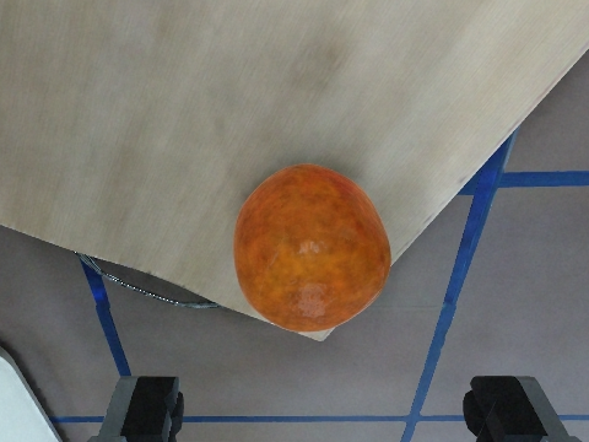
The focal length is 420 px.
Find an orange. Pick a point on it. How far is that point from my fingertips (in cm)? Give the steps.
Where the fingertips would meet: pixel (324, 384), depth ≈ 11.6 cm
Orange: pixel (331, 228), depth ≈ 16.2 cm
Ahead = object depth - fingertip depth = 16.2 - 11.6 = 4.6 cm
Right of the fingertips ≈ 0.8 cm
Down from the fingertips ≈ -4.2 cm
Straight-line distance = √(ahead² + right² + down²) = √(4.6² + 0.8² + (-4.2)²) = 6.3 cm
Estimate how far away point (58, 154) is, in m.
0.208
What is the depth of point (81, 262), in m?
0.269
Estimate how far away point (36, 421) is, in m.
0.369
